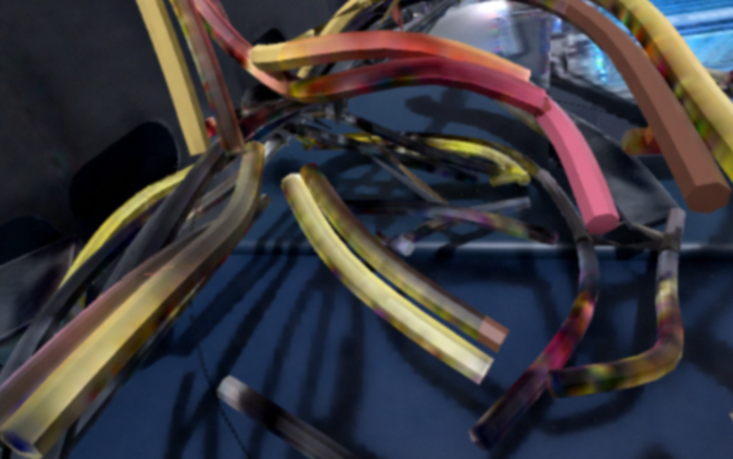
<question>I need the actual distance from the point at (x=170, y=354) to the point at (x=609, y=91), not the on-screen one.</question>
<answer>The distance is about 115 mm.</answer>
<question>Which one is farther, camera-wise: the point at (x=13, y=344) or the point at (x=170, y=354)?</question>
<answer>I'd go with the point at (x=170, y=354).</answer>
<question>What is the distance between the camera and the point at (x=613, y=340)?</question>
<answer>Somewhere near 76 mm.</answer>
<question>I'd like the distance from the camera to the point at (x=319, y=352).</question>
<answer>It's roughly 88 mm from the lens.</answer>
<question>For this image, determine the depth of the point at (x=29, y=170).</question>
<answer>Roughly 84 mm from the viewpoint.</answer>
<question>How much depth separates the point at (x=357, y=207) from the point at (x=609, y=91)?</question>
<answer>38 mm farther.</answer>
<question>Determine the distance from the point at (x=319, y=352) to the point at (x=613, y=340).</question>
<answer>Just about 48 mm.</answer>
